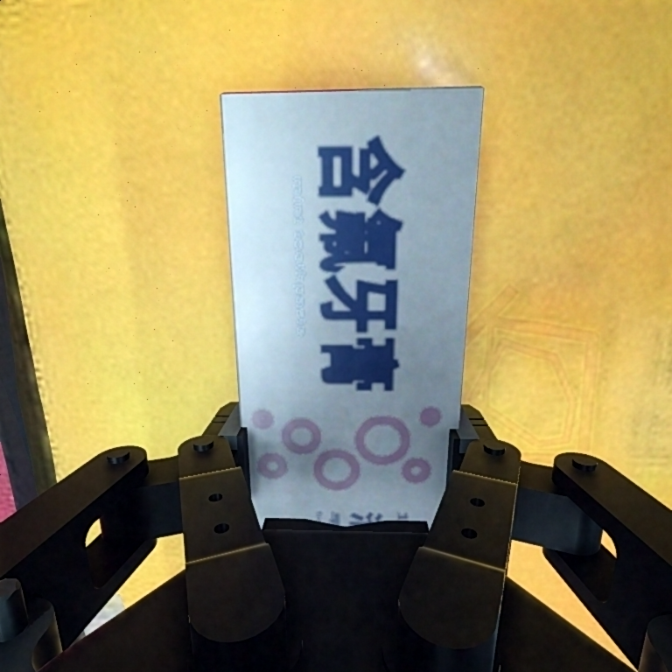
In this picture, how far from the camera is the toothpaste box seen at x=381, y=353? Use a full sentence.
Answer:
The scene depth at the toothpaste box seen at x=381, y=353 is 11.9 cm.
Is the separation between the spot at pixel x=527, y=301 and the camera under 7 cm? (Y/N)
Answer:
N
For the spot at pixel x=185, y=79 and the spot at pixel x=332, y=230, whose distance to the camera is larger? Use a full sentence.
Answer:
Seen from the camera, of the spot at pixel x=185, y=79 and the spot at pixel x=332, y=230 the further one is the spot at pixel x=185, y=79.
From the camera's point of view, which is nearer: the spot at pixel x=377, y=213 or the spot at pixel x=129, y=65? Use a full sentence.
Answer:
Of the two, the spot at pixel x=377, y=213 and the spot at pixel x=129, y=65, the one nearest the camera is the spot at pixel x=377, y=213.
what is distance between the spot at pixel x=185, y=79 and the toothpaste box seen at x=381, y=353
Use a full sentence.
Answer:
The spot at pixel x=185, y=79 and the toothpaste box seen at x=381, y=353 are 10.5 cm apart.
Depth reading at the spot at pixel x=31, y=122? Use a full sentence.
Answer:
The camera sees the spot at pixel x=31, y=122 at a depth of 14.9 cm.
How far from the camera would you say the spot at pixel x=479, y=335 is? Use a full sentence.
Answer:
The estimated depth of the spot at pixel x=479, y=335 from the camera is 16.2 cm.
